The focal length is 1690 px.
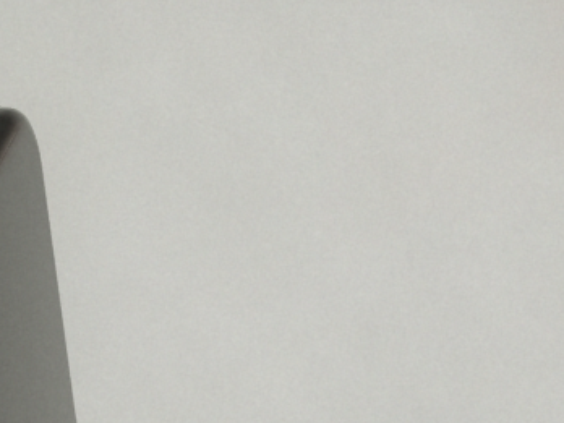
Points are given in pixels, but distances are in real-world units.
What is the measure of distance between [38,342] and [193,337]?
0.419 feet

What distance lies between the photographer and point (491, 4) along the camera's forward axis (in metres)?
0.173

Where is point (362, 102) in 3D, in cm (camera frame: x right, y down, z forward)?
(0.9, -1.2, 18.1)

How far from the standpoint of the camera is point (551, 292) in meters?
0.189

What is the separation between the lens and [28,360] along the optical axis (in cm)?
6.9

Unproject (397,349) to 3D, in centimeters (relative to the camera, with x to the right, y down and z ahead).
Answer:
(1.3, 1.6, 19.6)

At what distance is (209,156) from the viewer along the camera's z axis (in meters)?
0.186

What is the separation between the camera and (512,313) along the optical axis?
191mm

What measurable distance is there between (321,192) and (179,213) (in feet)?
0.053

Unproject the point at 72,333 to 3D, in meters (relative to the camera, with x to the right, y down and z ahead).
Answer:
(-0.024, 0.014, 0.200)

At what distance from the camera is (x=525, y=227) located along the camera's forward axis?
18.6cm

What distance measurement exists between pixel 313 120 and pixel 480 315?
3.0 cm

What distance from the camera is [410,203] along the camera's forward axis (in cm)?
18.6

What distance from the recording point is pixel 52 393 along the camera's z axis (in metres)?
0.073

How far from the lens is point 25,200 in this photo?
0.069 metres
